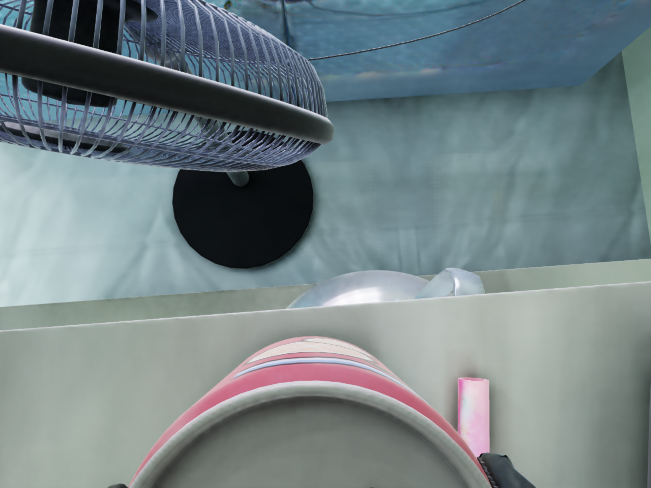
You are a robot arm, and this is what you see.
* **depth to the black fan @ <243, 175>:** 1.37 m
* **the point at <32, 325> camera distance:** 0.57 m
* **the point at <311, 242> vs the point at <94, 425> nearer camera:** the point at <94, 425>
